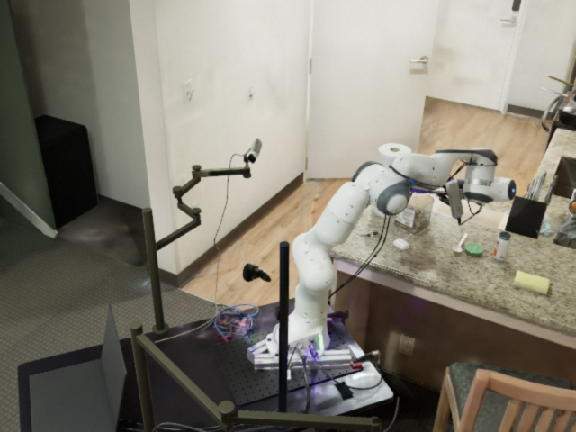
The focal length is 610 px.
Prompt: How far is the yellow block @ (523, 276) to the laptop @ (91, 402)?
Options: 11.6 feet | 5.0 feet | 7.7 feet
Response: 5.0 feet

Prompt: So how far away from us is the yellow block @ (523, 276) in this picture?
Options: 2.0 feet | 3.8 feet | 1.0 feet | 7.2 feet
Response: 7.2 feet

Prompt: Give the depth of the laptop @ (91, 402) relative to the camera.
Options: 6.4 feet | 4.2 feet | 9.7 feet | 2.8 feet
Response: 6.4 feet

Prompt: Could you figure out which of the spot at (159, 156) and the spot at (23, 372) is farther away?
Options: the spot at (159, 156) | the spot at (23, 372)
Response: the spot at (159, 156)

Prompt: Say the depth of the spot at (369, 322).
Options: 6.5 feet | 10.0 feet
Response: 10.0 feet

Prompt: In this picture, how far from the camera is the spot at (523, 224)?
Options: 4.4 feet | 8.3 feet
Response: 8.3 feet

